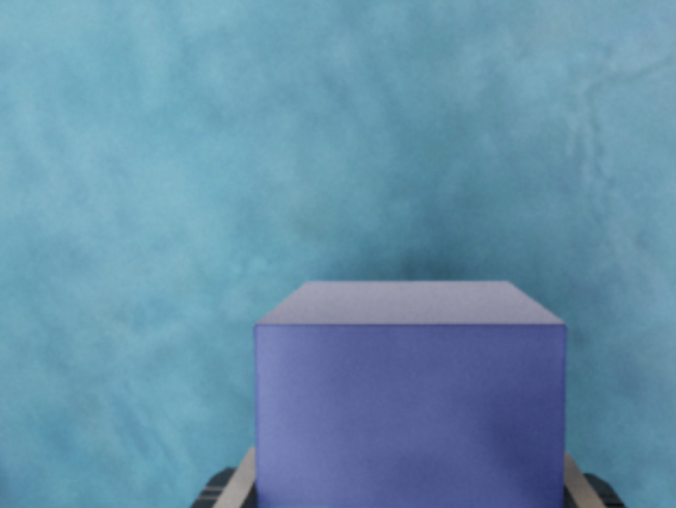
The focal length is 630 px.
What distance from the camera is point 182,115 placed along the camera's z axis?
20.8 centimetres

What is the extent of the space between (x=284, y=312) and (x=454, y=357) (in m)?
0.04

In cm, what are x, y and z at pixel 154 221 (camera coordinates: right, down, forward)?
(-5.9, -1.0, 21.2)

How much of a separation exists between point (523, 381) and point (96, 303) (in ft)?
0.50

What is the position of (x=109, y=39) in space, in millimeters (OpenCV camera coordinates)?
(-72, -67, 209)

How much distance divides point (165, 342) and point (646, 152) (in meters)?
0.17

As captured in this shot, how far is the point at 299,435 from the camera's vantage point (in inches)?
4.76

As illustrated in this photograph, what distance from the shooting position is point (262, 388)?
12.1 centimetres

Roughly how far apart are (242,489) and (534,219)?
12.5 cm

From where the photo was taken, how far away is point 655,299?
0.20 m

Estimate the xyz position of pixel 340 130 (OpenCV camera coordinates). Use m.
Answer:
(0.001, -0.039, 0.203)

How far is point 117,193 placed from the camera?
0.21 m

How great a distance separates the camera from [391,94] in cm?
20.1

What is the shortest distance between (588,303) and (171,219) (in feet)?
0.45

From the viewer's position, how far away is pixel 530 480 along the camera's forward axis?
0.12 m

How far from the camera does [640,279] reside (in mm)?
197

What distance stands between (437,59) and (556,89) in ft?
0.12

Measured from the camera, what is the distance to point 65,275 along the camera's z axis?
216 millimetres
